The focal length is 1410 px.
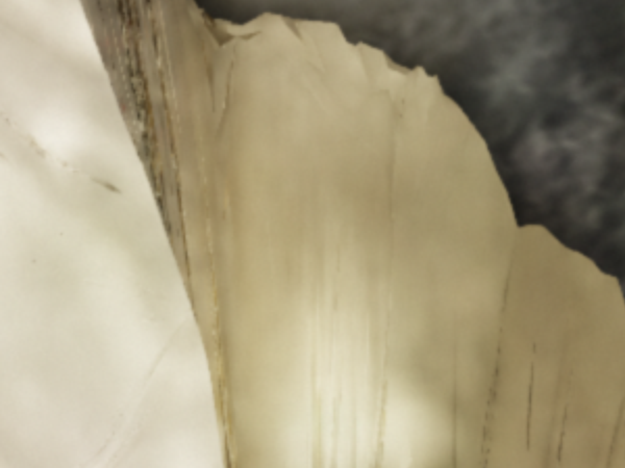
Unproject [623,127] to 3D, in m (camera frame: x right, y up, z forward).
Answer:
(0.026, 0.009, 0.122)

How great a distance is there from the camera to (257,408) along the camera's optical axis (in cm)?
9.9

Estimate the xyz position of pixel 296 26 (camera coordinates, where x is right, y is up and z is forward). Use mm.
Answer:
(-1, 17, 114)

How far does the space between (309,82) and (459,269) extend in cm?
1.9

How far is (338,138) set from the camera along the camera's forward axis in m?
0.11

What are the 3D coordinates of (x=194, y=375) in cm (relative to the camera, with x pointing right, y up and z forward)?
(-0.7, -0.8, 8.4)

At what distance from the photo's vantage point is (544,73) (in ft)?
0.39

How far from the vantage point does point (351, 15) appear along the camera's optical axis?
0.374ft

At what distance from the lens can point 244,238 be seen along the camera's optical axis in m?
0.10

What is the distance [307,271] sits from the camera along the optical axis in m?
0.10

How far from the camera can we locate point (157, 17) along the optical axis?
101 mm

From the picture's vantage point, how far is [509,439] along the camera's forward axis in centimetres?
9.9

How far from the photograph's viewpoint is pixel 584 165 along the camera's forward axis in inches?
4.91
